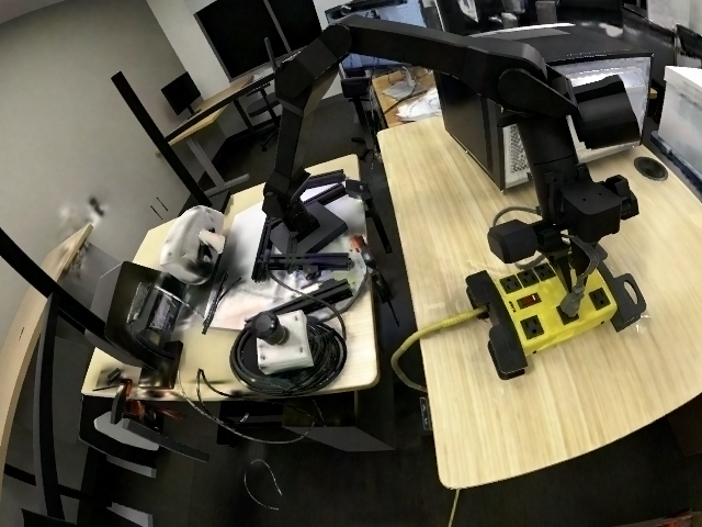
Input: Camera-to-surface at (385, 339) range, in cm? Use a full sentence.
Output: The distance between the camera and the surface at (385, 339) comes out to 137.2 centimeters.
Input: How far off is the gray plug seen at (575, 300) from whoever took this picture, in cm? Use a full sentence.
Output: The depth at the gray plug seen at (575, 300) is 30.9 centimeters.
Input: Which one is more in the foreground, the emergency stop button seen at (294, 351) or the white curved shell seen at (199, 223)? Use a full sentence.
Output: When the emergency stop button seen at (294, 351) and the white curved shell seen at (199, 223) are compared by distance to the camera, the closer is the emergency stop button.
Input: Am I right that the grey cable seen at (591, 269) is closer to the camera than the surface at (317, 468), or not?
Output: Yep.
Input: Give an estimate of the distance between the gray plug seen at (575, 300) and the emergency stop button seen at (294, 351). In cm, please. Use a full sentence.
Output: The gray plug seen at (575, 300) and the emergency stop button seen at (294, 351) sit about 37.0 centimeters from each other.
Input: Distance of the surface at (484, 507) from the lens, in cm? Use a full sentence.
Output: In this image, the depth of the surface at (484, 507) is roughly 79.3 centimeters.
